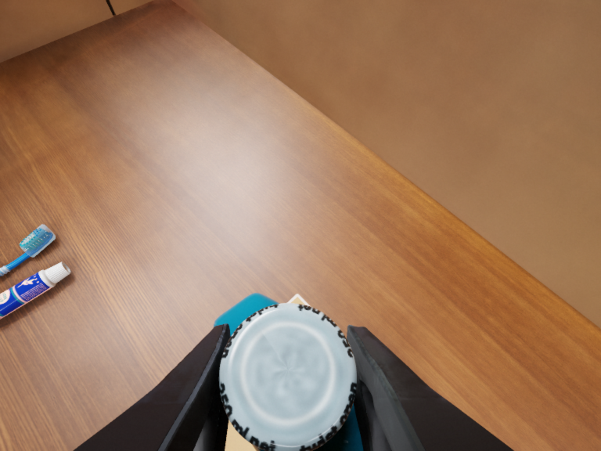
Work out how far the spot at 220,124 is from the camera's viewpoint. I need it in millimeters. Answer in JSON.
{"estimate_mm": 488}
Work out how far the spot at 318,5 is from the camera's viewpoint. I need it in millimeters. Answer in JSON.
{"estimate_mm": 383}
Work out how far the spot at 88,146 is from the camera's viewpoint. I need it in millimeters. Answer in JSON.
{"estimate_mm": 462}
